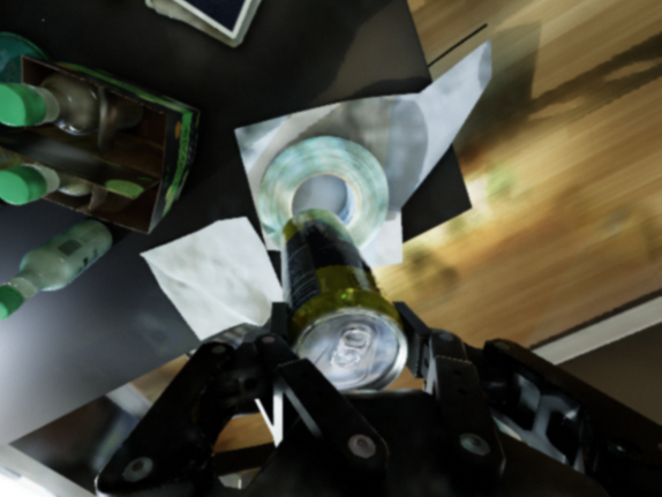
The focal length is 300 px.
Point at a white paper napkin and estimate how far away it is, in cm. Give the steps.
Pixel: (226, 254)
Edges: (172, 301), (269, 260)
Size in pixels = √((269 − 172)² + (301 − 260)²) = 105 px
Actual size ≈ 16.1 cm
Depth = focal length × actual size ÷ size in pixels = 300 × 16.1 ÷ 105 = 46.0 cm
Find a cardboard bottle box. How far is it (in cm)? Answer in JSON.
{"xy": [149, 153], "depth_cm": 32.0}
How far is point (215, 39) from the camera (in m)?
0.322
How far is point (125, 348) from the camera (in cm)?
49.6
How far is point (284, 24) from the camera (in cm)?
32.0
